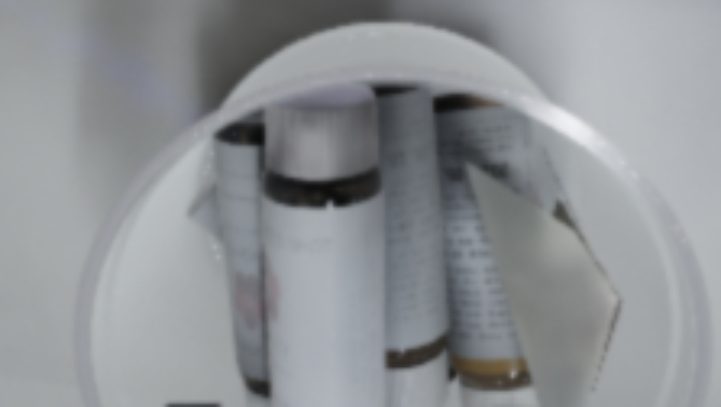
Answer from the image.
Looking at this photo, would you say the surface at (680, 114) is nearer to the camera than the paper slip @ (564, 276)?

no

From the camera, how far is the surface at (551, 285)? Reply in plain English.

From the viewpoint of this photo, the surface at (551, 285) is 0.190 metres away.

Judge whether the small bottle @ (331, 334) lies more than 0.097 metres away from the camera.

yes

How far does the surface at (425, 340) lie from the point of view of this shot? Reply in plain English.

From the lens, the surface at (425, 340) is about 0.199 metres away.

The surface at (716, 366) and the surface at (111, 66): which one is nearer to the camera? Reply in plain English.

Of the surface at (716, 366) and the surface at (111, 66), the camera is closer to the surface at (111, 66).

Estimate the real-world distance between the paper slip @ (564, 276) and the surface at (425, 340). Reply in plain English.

The distance of the paper slip @ (564, 276) from the surface at (425, 340) is about 0.033 metres.

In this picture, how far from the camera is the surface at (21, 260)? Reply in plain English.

From the lens, the surface at (21, 260) is about 0.250 metres away.

